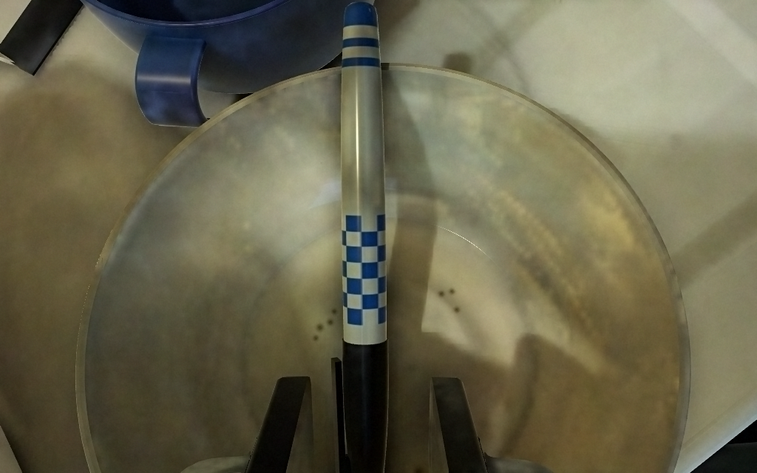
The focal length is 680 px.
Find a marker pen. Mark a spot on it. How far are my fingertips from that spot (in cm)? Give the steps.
Where the fingertips would meet: pixel (370, 417), depth: about 14.2 cm
Marker pen: pixel (372, 294), depth: about 17.3 cm
Forward = object depth - fingertip depth = 17.3 - 14.2 = 3.1 cm
Right of the fingertips: about 0.0 cm
Down from the fingertips: about -2.3 cm
Total distance = sqrt(forward^2 + right^2 + down^2) = sqrt(3.1^2 + 0.0^2 + (-2.3)^2) = 3.9 cm
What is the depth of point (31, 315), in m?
0.22
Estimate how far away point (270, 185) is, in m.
0.20
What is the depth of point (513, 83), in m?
0.23
